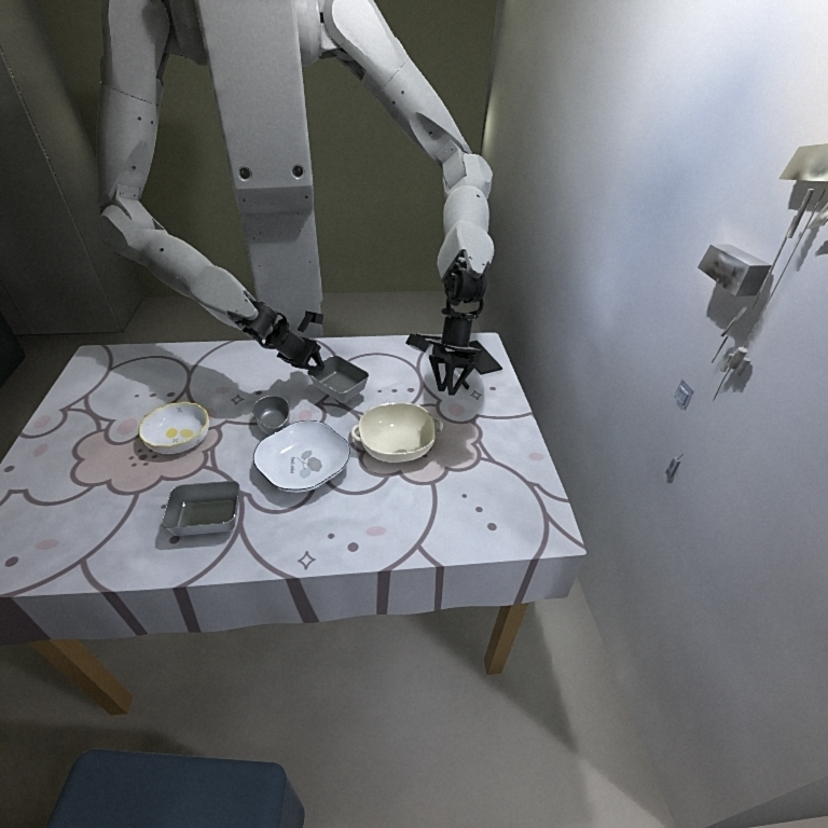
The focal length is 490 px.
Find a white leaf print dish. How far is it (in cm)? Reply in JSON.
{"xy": [290, 457], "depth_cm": 107.0}
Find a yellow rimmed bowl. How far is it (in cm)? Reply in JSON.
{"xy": [184, 418], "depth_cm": 114.9}
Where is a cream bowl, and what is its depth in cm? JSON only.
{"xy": [405, 423], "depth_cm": 116.1}
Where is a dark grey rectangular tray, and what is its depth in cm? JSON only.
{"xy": [331, 382], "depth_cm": 123.6}
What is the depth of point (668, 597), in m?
1.174
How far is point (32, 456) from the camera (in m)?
1.053
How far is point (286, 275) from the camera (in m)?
1.357
